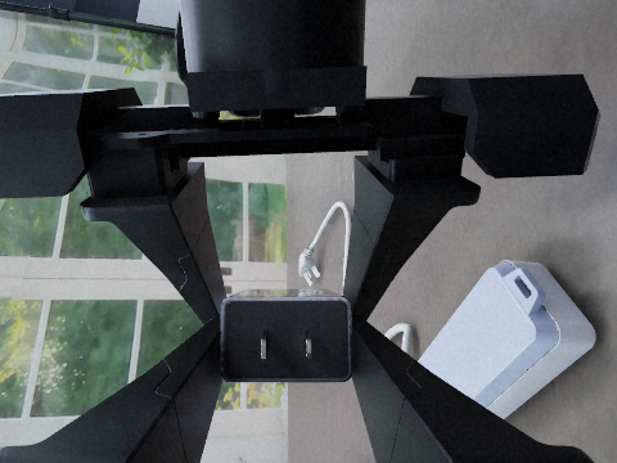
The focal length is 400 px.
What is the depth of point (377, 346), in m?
0.115
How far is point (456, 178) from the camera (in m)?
0.131
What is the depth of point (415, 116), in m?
0.133
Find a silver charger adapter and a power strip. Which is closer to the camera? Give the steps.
Silver charger adapter: at (323, 336), depth ≈ 12.6 cm
Power strip: at (531, 340), depth ≈ 17.3 cm
Depths: 12.6 < 17.3
Answer: silver charger adapter
